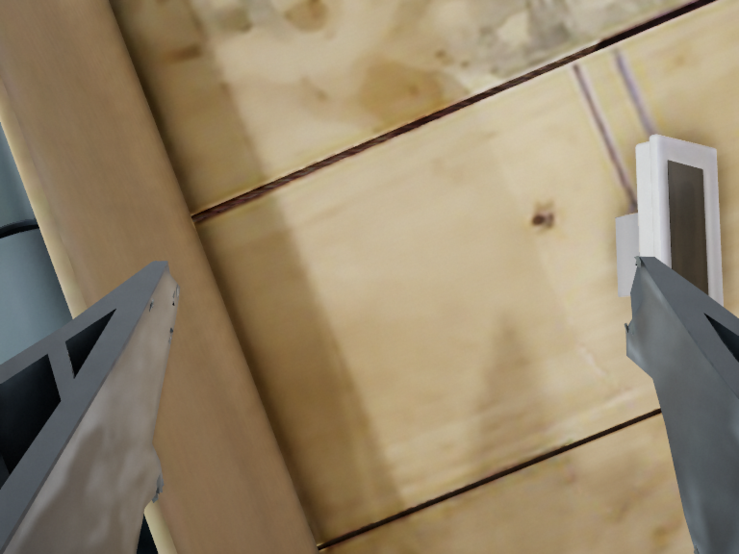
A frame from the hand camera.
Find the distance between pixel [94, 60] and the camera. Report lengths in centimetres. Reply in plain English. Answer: Pixel [94, 60] sits about 23.5 centimeters away.
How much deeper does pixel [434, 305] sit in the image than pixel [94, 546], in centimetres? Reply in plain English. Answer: Approximately 21.0 centimeters.
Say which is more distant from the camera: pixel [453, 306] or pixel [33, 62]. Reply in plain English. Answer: That's pixel [453, 306].
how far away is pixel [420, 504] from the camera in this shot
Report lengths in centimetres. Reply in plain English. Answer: Its depth is about 26.6 centimeters.
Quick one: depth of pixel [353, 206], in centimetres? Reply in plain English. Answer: Approximately 27.5 centimeters.
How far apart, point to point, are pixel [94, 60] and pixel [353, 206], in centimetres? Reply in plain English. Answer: Approximately 8.8 centimeters.
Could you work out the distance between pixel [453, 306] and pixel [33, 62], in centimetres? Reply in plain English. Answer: That's roughly 14.2 centimeters.
